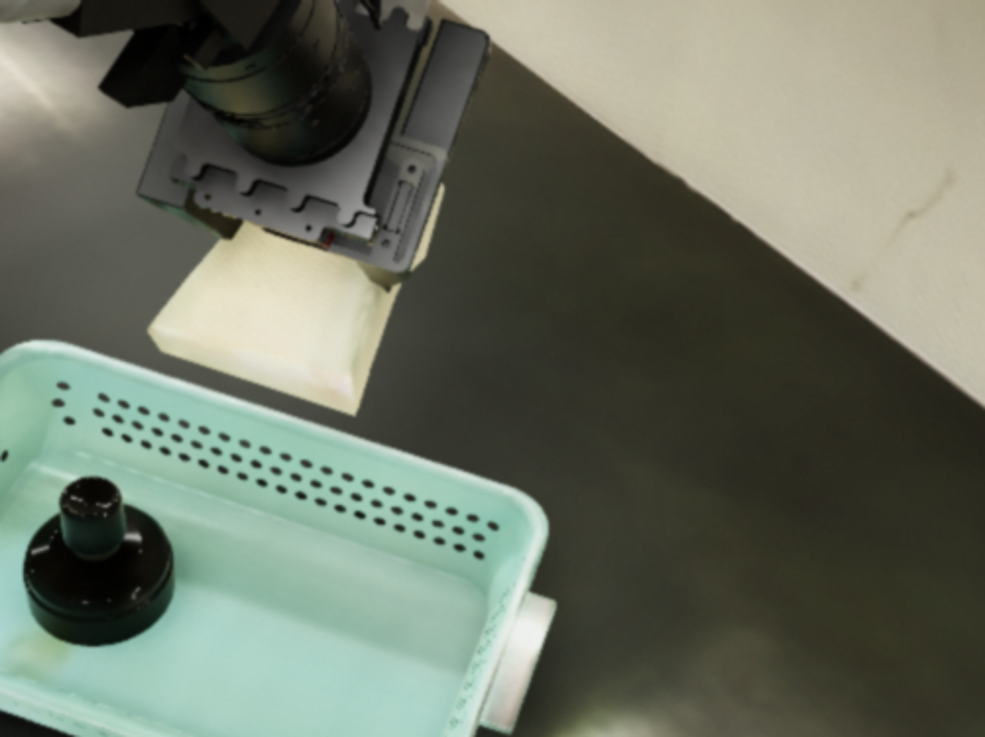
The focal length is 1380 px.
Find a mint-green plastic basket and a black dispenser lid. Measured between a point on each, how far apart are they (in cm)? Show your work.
Mint-green plastic basket: at (368, 649), depth: about 63.8 cm
Black dispenser lid: at (116, 580), depth: about 60.7 cm
Offset across the image: about 11.3 cm
Depth offset = 63.8 - 60.7 = 3.1 cm
Distance = sqrt(offset across the image^2 + depth offset^2) = sqrt(11.3^2 + 3.1^2) = 11.7 cm
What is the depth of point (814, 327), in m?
0.851
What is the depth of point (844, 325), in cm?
85.7
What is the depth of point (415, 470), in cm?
64.7
